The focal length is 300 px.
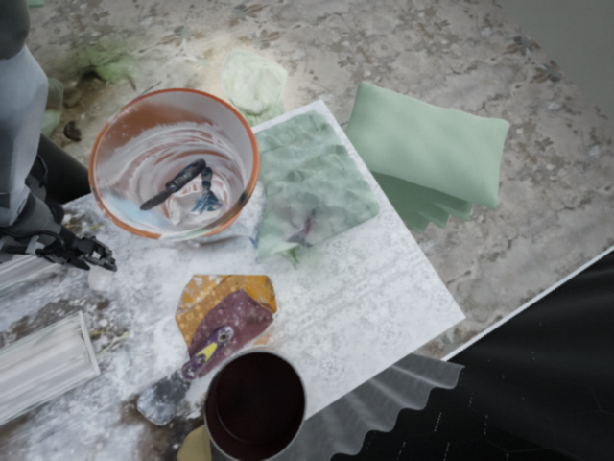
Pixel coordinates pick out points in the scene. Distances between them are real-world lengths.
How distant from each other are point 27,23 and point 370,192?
59.8 centimetres

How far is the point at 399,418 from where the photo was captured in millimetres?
1171

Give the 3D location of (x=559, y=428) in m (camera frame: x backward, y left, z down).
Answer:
(-0.721, -0.612, 0.480)

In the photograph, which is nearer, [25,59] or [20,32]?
[20,32]

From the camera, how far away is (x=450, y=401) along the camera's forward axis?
1096mm

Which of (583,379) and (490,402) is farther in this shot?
(490,402)

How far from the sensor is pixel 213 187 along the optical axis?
69.1 cm

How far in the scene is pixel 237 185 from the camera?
2.261 ft

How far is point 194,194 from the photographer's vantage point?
0.617 metres

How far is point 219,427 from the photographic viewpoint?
53.1 cm

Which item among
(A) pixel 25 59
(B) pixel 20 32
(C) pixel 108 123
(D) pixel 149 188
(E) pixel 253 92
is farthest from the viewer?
(E) pixel 253 92

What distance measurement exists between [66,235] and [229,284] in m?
0.291

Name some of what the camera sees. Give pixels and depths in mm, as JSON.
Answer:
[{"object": "purple handled putty knife", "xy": [157, 402], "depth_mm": 548}, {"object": "round grey container", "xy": [269, 379], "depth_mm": 581}, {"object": "maroon sheet", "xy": [247, 317], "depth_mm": 612}, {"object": "white plaster molding", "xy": [44, 375], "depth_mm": 538}, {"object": "pale green cloth", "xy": [307, 190], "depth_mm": 677}, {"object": "orange sheet", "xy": [186, 316], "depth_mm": 609}]

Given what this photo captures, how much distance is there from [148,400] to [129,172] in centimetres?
43.1

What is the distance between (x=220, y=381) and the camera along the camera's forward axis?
1.888ft

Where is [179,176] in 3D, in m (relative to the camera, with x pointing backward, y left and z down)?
(-0.620, 0.265, -0.113)

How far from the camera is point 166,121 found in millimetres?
587

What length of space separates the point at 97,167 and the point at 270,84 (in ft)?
3.241
